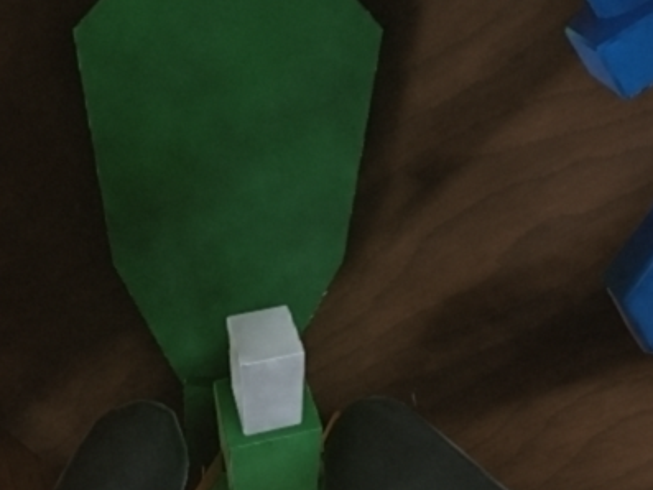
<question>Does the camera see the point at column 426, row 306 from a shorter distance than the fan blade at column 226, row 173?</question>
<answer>No</answer>
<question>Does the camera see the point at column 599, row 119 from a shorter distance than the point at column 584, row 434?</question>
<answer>Yes</answer>
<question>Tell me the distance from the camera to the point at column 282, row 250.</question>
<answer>9.0 cm</answer>
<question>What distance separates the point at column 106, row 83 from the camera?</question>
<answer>7.3 cm</answer>
